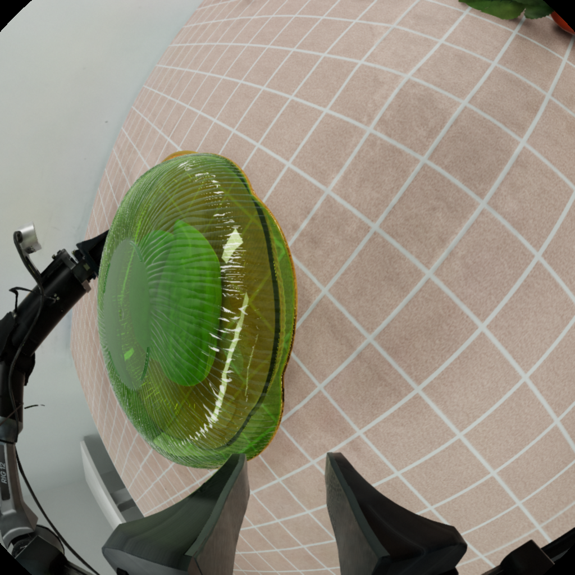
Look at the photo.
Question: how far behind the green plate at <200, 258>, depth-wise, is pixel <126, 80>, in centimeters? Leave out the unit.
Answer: 21.9

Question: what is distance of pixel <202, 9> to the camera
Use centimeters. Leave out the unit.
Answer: 26.9

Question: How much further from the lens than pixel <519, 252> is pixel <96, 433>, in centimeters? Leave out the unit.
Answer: 105.1

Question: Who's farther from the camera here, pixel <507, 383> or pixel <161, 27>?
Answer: pixel <161, 27>

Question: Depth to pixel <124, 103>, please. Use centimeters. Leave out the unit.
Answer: 36.3

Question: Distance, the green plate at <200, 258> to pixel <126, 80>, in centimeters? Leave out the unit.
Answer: 51.9

